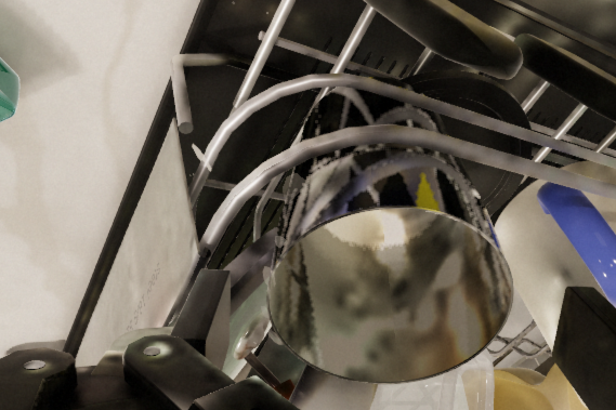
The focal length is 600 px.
If the gripper moves 40 millimeters in the direction it points, is it still short of the metal cup seen at column 426, row 242, or not?
Answer: yes
What is the lateral distance, with direction, from the gripper tips to the dish rack seen at column 125, row 303?
Answer: 93 millimeters to the left
Find the depth of the dish rack seen at column 125, row 303.
Answer: 235 millimeters
how far do I still have to push forward to be even with the point at column 469, row 94
Answer: 87 millimeters
